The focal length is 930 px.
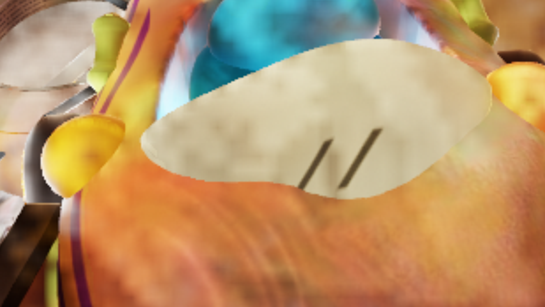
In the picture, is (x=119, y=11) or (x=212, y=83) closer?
(x=212, y=83)

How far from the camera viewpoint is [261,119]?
116 mm

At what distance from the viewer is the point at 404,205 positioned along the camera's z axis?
0.361 ft

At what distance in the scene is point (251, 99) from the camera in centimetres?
11.7

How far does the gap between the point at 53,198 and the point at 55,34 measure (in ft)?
0.80

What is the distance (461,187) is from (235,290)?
0.03 m

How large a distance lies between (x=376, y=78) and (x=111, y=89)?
43 mm

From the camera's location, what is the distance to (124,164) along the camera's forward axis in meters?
0.12

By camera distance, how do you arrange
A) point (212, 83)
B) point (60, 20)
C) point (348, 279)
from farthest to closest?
1. point (60, 20)
2. point (212, 83)
3. point (348, 279)

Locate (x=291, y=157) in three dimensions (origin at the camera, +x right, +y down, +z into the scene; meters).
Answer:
(0.002, 0.001, 0.113)

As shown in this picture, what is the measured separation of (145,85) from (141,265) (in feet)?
0.10

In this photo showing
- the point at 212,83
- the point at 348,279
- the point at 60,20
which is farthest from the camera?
the point at 60,20

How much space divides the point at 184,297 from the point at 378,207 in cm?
2.5

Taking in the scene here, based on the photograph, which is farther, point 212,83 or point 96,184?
point 212,83

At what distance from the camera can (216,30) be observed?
0.491 ft

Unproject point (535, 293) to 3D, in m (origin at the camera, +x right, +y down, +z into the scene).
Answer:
(0.031, 0.017, 0.109)

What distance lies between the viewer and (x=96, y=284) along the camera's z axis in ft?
0.37

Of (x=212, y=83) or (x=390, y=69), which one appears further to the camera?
(x=212, y=83)

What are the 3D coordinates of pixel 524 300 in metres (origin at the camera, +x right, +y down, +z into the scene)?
(0.030, 0.017, 0.109)

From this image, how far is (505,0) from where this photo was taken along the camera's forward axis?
39.1cm

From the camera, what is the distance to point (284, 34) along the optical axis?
14.7 cm

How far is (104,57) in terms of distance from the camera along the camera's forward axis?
147 millimetres
